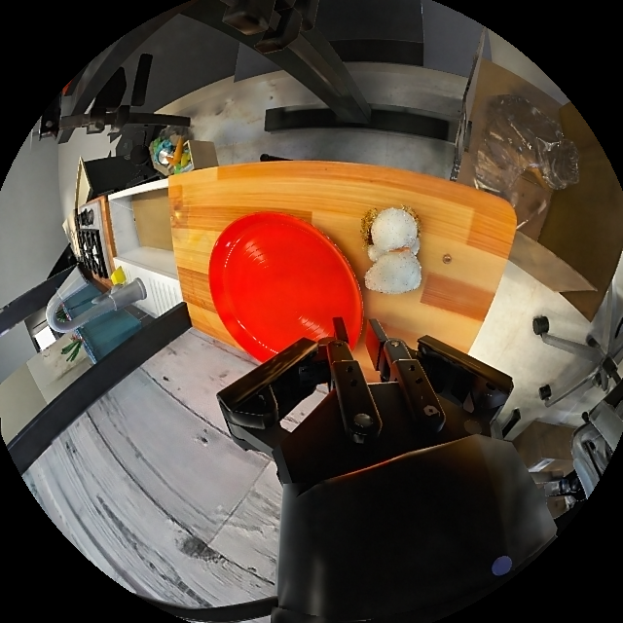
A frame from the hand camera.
Which is farther away in this picture, the gray faucet at pixel (62, 294) or point (87, 342)?
Point (87, 342).

Find the depth of point (331, 413). Measure in cm. Roughly is fine.
8cm.

Which lies at a shorter distance from the camera: point (158, 209) or point (180, 249)?
Point (180, 249).

How far back from the lens is point (307, 174)? Measure in cm. Roughly is fine.
17cm.

